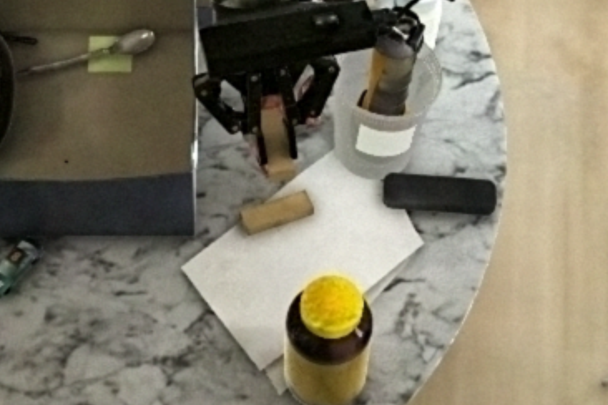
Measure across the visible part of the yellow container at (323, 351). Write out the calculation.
Actual size ≈ 7.8 cm
Opposite edges: (284, 347), (368, 356)
Size in pixels = √((368 − 284)² + (356 − 347)²) = 84 px
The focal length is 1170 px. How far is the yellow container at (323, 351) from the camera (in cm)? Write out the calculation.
Distance from the camera = focal length × actual size / size in pixels = 1170 × 7.8 / 84 = 108.6 cm
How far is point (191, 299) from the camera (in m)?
1.199
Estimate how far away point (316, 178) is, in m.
1.280
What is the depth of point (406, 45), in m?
1.135
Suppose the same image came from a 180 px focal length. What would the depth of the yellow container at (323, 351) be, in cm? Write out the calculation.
Distance from the camera = focal length × actual size / size in pixels = 180 × 7.8 / 84 = 16.7 cm
